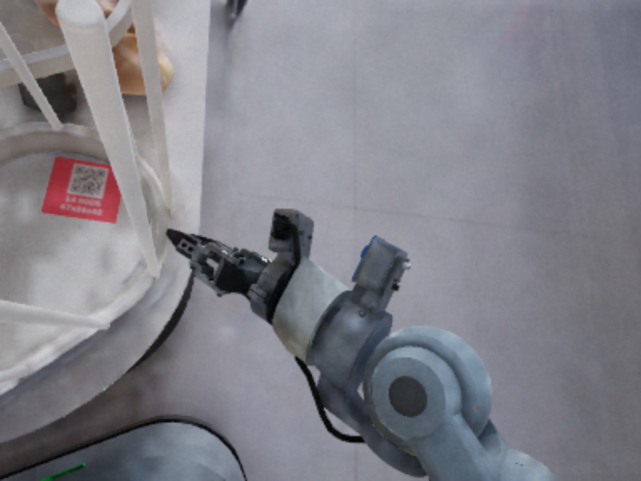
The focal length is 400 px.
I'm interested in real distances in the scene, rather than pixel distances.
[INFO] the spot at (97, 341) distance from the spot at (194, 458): 26 cm.
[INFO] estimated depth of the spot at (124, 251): 46 cm.
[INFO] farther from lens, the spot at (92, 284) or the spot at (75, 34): The spot at (92, 284).
